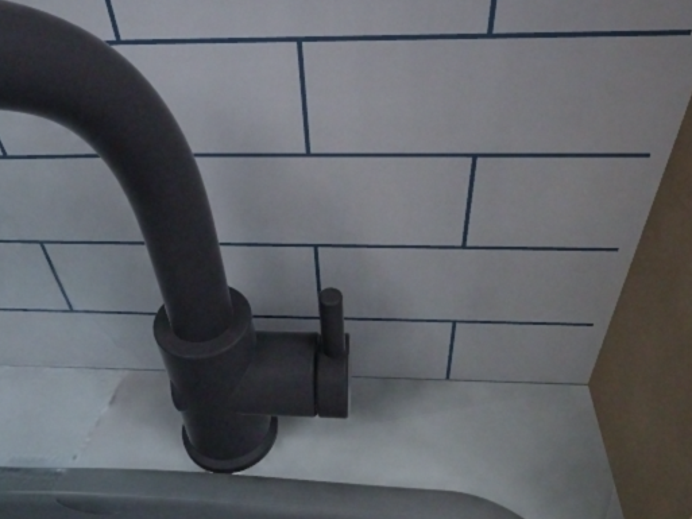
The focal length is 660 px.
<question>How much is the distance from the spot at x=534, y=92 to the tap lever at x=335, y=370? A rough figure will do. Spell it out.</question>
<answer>Ten centimetres</answer>
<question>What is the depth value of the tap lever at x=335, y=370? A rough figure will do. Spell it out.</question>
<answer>Twenty-one centimetres</answer>
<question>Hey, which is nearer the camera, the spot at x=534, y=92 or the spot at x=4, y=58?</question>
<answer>The spot at x=4, y=58</answer>
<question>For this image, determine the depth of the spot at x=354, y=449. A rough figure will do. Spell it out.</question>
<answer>Twenty-five centimetres</answer>
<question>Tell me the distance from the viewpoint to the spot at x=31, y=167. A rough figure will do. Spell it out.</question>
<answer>Twenty-one centimetres</answer>
